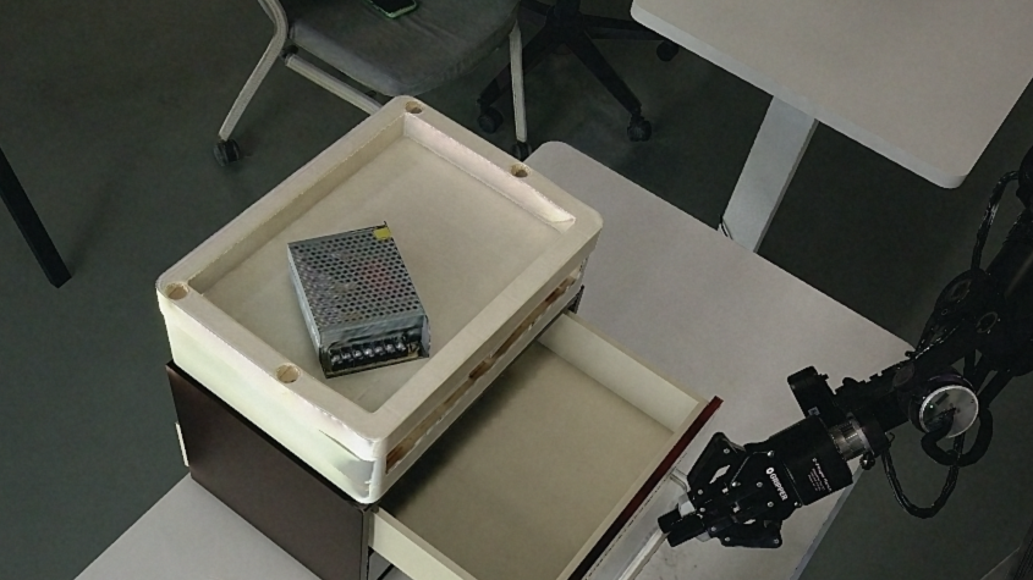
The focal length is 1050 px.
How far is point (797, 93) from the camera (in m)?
1.64
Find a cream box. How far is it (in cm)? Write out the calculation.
Pixel: (443, 215)
Edge pixels: (243, 415), (499, 149)
Span in pixels = sqrt((499 - 243)**2 + (415 - 149)**2) = 369 px
Actual span ~ 36.2 cm
Distance = focal length * actual span / span in pixels = 1050 * 36.2 / 369 = 103.0 cm
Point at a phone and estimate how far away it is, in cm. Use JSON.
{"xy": [389, 4], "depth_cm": 207.4}
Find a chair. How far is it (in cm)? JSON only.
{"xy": [428, 44], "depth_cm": 203.9}
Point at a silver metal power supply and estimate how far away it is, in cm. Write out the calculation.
Pixel: (386, 321)
Edge pixels: (344, 232), (374, 368)
Span in pixels = sqrt((374 - 344)**2 + (368 - 232)**2) = 139 px
Actual span ~ 12.9 cm
Distance = focal length * actual span / span in pixels = 1050 * 12.9 / 139 = 97.4 cm
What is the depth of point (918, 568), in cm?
208.9
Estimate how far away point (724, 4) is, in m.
1.74
